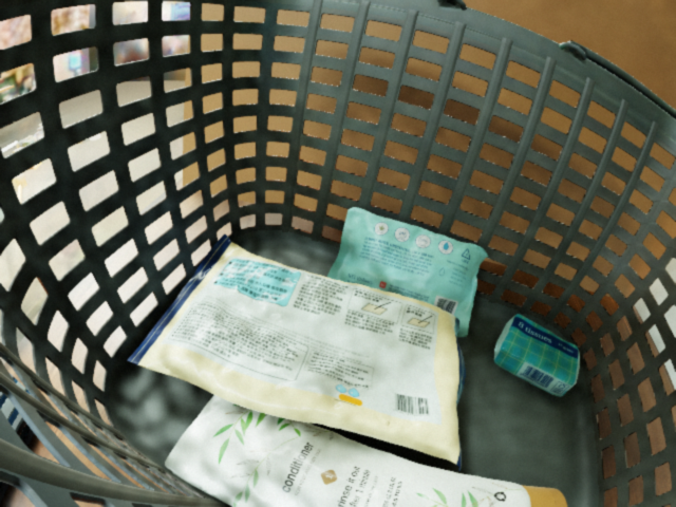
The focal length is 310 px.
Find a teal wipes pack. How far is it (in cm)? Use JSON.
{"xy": [408, 267], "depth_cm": 23.9}
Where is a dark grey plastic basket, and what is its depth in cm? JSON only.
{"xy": [526, 436], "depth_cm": 17.5}
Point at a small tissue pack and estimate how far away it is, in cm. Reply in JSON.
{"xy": [554, 371], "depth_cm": 19.3}
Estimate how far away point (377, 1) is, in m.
0.17
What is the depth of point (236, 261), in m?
0.24
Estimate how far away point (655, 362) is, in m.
0.13
